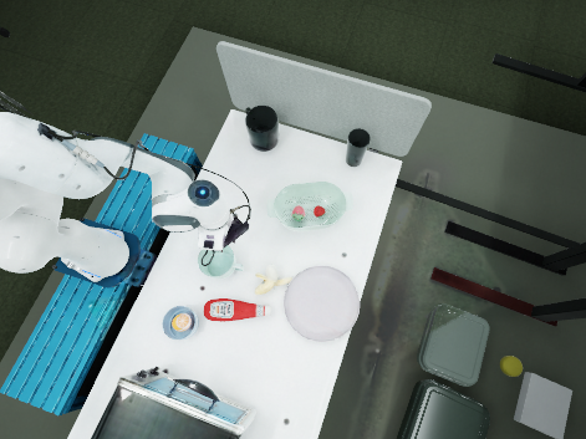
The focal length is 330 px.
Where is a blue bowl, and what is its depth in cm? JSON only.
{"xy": [167, 331], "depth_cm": 112.1}
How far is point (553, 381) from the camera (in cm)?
165.9
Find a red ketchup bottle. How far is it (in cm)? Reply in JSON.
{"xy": [212, 309], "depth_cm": 110.4}
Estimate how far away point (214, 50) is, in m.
2.231
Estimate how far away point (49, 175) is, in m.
0.545
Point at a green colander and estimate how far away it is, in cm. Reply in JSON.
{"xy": [294, 189], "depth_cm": 123.8}
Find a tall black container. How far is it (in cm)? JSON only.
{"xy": [357, 134], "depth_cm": 124.7}
